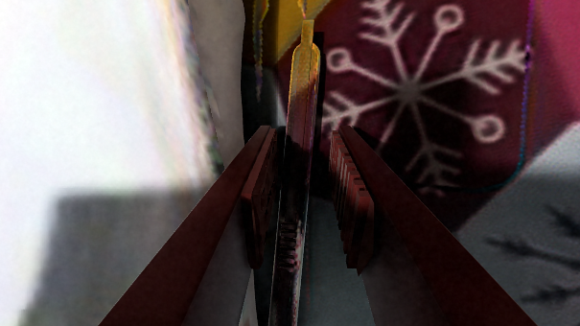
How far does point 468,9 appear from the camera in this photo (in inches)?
3.16

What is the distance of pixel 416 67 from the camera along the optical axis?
0.082 metres

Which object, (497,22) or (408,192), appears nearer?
(408,192)

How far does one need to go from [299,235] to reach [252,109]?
2.21 inches

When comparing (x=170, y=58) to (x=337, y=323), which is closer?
(x=170, y=58)

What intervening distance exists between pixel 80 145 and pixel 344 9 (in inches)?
3.98

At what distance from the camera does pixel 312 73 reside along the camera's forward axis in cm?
7.7

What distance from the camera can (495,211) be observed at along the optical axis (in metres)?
0.077

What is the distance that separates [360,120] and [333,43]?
34 mm

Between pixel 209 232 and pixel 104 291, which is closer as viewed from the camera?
pixel 209 232

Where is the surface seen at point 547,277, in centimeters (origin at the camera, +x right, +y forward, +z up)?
(8.9, 7.4, -4.0)

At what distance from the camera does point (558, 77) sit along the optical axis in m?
0.075

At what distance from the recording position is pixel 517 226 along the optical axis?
0.075 meters

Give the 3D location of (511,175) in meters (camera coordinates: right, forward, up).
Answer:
(0.079, 0.076, -0.005)

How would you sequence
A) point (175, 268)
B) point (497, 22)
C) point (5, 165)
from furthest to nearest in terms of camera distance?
point (497, 22), point (5, 165), point (175, 268)

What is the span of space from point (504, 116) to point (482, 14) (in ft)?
0.127

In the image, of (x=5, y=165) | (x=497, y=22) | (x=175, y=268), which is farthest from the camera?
(x=497, y=22)

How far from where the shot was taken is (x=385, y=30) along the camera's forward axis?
8.4 centimetres

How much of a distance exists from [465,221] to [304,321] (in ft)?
0.242

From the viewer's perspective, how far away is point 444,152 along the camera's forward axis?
80mm

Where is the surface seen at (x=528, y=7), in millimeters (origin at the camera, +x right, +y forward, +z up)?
(86, 78, 56)

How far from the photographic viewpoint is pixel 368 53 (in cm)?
8.5
